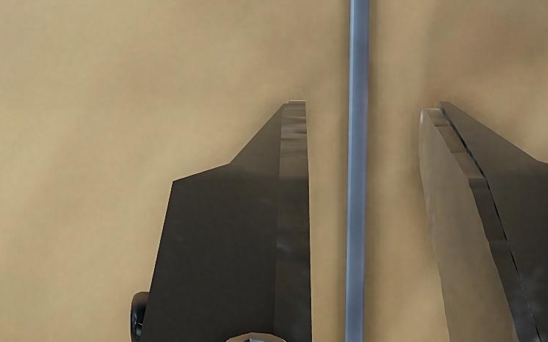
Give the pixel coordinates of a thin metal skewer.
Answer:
(361, 59)

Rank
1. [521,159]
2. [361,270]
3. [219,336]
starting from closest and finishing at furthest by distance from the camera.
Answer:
1. [219,336]
2. [521,159]
3. [361,270]

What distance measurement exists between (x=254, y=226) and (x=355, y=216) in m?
0.053

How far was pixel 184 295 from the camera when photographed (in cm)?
8.3

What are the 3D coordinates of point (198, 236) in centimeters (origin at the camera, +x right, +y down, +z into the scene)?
(-0.6, 0.5, 9.1)

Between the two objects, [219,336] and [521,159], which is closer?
[219,336]

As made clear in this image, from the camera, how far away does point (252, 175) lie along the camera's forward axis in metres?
0.101

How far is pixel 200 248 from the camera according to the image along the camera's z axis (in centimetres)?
8.9

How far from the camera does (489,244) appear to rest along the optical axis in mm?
89

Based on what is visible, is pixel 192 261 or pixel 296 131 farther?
pixel 296 131

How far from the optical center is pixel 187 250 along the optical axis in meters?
0.089

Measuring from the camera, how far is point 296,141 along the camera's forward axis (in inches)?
4.42

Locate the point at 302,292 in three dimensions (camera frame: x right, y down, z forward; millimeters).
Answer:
(2, 9, 83)

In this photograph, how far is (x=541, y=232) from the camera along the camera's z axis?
91mm

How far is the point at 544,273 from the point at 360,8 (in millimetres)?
64

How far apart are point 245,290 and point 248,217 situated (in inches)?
0.45

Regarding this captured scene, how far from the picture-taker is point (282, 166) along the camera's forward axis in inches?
4.05
